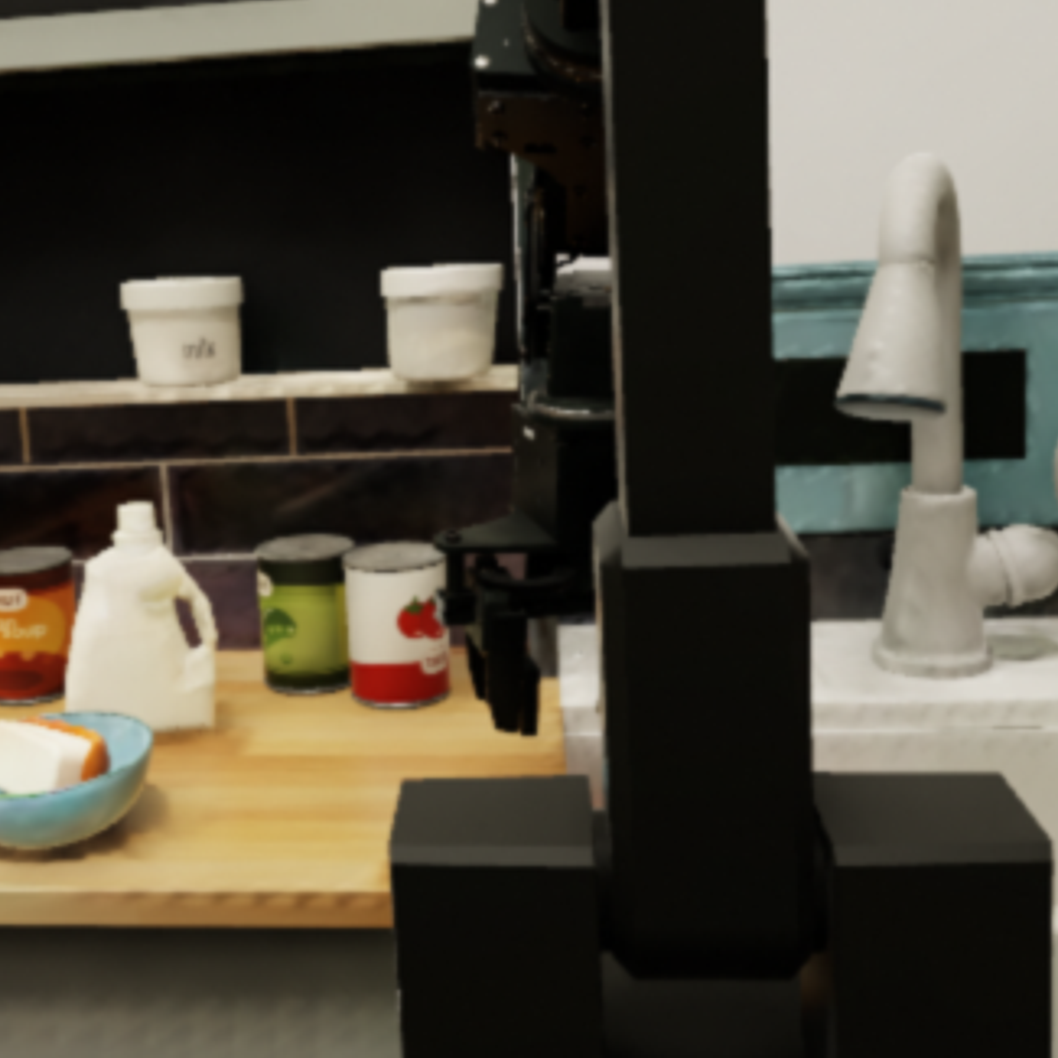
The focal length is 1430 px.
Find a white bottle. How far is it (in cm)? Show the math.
Pixel: (115, 672)
Endpoints: (72, 638), (214, 643)
Size in pixels = √((214 - 72)² + (643 - 638)²) = 142 px
Real size ≈ 5.7 cm
Distance from the camera = focal length · real size / size in pixels = 1430 · 5.7 / 142 = 57.4 cm
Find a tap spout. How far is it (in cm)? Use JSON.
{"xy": [926, 242], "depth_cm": 51.3}
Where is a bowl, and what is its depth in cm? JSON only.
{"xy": [1, 825], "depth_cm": 45.8}
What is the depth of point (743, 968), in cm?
20.2
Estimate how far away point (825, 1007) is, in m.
0.207
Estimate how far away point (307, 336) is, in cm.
67.1
